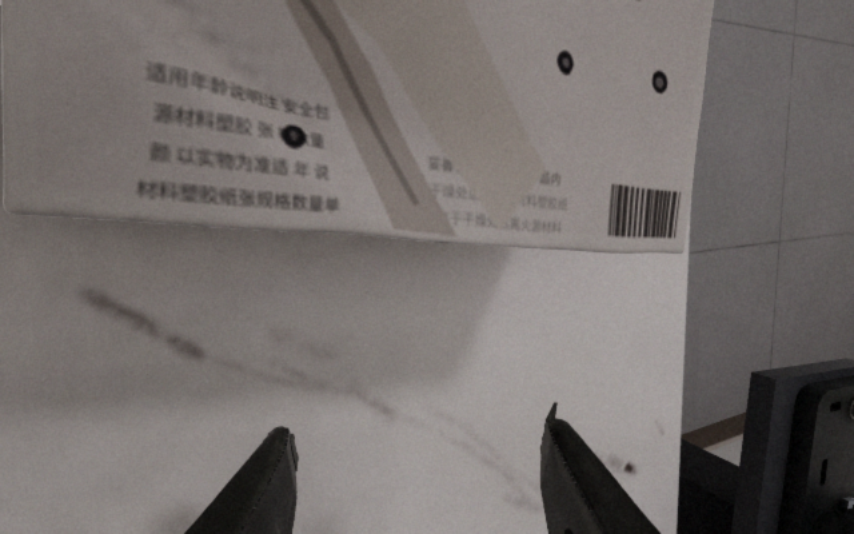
pixel column 482, row 232 ahead of fingertips along the tool axis - 19 millimeters.
pixel column 419, row 423 fingertip range - 77 millimeters.
sideways offset of pixel column 46, row 522 from fingertips - Left: 102 millimeters.
